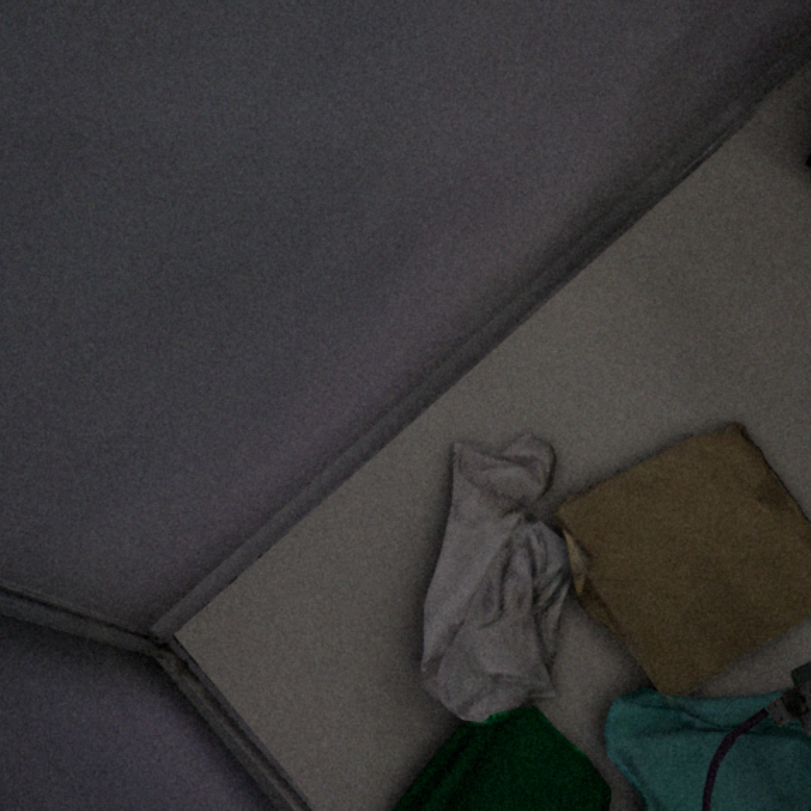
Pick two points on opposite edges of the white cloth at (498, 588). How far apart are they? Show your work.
True size ≈ 29.2 cm
Opposite edges: (479, 722), (520, 436)
Size in the image = √((520 - 479)² + (722 - 436)²) = 289 px
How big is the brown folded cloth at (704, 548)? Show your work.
True size ≈ 24.0 cm
Opposite edges: (594, 618), (791, 493)
Size in the image = √((791 - 594)² + (618 - 493)²) = 233 px
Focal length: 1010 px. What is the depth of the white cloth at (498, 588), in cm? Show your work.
Depth = focal length × true size / size in the image = 1010 × 29.2 / 289 = 102.0 cm
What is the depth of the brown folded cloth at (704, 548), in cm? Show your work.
Depth = focal length × true size / size in the image = 1010 × 24.0 / 233 = 104.0 cm
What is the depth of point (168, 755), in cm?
80.9
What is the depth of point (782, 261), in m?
1.133
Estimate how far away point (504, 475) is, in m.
1.045
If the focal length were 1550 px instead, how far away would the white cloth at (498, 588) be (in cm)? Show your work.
Depth = focal length × true size / size in the image = 1550 × 29.2 / 289 = 156.6 cm
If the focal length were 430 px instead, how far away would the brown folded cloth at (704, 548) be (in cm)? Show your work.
Depth = focal length × true size / size in the image = 430 × 24.0 / 233 = 44.3 cm
